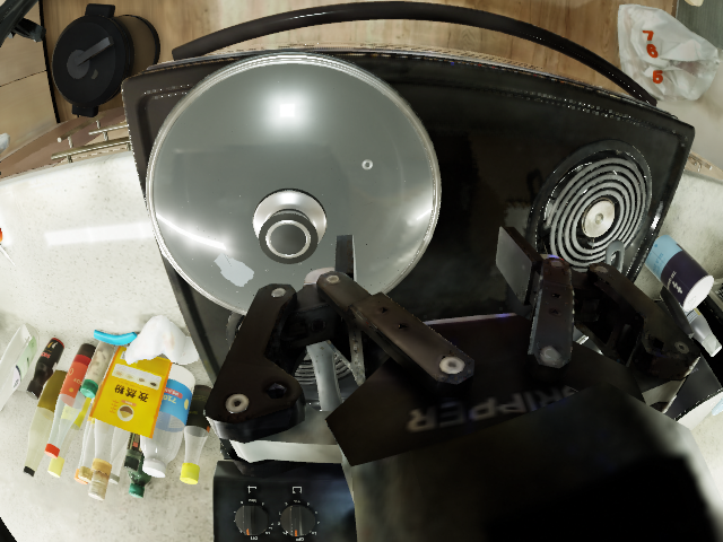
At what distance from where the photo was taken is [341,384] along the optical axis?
0.60 metres

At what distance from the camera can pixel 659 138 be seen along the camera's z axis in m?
0.36

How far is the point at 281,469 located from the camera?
0.08 metres

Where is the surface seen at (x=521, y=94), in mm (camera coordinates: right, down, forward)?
(169, -187, 319)

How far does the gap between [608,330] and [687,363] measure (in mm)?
45

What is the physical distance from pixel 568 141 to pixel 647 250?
0.29 meters

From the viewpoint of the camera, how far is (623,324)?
99mm

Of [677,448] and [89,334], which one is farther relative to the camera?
[89,334]

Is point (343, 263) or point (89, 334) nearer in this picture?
point (343, 263)

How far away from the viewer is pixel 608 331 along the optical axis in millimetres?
115

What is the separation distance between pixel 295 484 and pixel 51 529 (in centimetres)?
61.4

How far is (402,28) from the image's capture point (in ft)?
3.29

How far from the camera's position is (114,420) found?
0.45 m

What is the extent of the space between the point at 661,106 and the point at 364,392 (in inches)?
69.78

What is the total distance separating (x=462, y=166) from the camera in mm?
373

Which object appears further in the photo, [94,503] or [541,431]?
[94,503]

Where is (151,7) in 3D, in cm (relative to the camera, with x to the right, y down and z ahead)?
(-71.4, -89.9, 82.8)
